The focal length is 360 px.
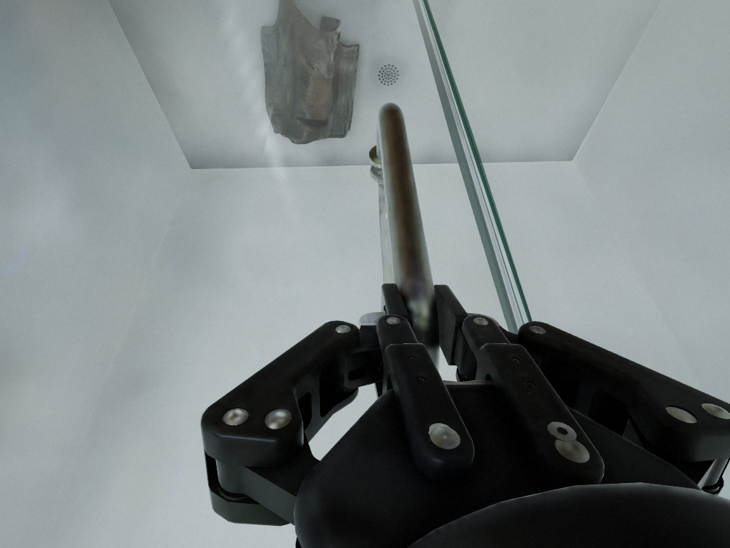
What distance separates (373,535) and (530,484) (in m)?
0.033

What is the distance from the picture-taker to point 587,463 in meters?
0.068

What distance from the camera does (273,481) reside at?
7.6 cm

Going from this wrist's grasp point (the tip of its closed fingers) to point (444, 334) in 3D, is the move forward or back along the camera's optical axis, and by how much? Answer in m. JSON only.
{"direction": "back", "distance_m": 0.022}

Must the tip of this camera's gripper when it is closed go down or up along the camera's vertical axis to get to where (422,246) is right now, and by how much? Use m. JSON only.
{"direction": "up", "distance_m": 0.027}

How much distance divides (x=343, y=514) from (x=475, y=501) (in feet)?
0.081

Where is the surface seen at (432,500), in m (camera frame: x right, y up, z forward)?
(0.013, -0.042, 0.066)

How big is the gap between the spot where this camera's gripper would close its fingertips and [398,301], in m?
0.027

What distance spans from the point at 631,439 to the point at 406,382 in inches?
2.49

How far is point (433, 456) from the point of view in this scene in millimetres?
69

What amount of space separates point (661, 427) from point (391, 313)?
0.278 ft

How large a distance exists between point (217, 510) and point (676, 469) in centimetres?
10.3

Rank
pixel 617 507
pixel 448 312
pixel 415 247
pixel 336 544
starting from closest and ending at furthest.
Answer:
pixel 617 507 → pixel 336 544 → pixel 448 312 → pixel 415 247

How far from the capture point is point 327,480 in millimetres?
70

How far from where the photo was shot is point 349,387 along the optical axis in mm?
123

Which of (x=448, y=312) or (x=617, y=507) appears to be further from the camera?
(x=448, y=312)

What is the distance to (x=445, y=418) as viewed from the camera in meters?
0.077

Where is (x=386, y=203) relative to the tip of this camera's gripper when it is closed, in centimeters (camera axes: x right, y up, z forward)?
(-1.1, 5.3, 2.6)

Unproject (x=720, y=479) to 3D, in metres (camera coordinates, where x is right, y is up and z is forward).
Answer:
(0.092, -0.053, 0.093)

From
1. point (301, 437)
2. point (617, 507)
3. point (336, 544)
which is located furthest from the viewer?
point (301, 437)

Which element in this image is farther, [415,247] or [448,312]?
[415,247]

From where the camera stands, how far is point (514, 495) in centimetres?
6.8

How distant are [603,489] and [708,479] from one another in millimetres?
81

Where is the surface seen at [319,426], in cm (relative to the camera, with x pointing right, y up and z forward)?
(-1.4, -4.8, 11.2)

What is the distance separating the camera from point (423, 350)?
0.335 feet

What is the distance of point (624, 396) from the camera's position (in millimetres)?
100

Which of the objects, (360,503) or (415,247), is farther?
(415,247)
